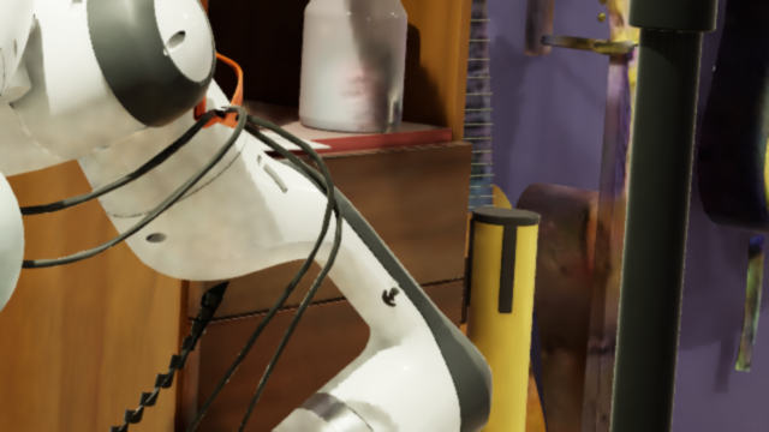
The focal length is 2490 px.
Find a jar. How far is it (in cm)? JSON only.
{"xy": [361, 89], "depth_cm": 208.1}
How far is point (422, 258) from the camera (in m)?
2.142
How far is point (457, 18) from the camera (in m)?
2.170
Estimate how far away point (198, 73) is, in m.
1.525
